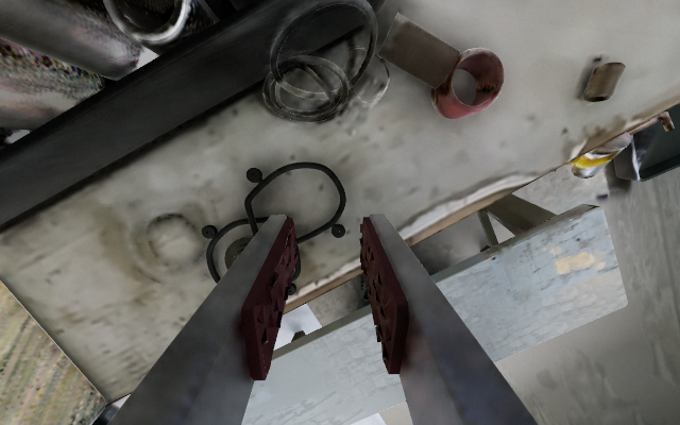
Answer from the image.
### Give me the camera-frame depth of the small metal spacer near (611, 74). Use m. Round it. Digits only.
0.08

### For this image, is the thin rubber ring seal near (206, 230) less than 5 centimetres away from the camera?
no

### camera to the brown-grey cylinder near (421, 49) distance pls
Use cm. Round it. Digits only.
7

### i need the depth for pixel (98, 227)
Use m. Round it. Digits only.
0.09

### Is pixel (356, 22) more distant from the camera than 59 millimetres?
yes

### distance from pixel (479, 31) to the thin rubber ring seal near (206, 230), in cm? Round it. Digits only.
13

